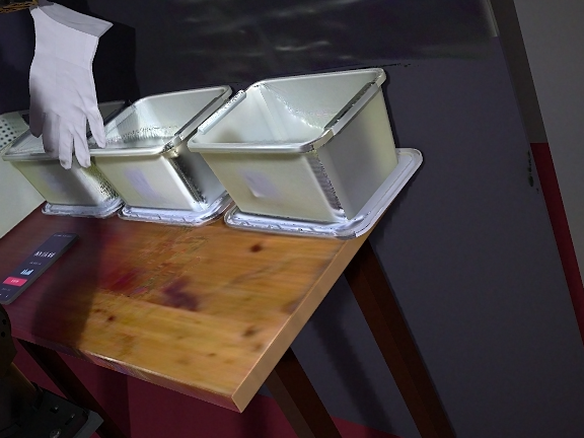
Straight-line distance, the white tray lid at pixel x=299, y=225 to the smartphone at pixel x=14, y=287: 19.2in.
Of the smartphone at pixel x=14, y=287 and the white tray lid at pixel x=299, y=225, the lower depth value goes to the white tray lid.
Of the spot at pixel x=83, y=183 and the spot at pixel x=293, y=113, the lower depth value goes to the spot at pixel x=293, y=113.
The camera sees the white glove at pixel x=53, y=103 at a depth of 39.0in.
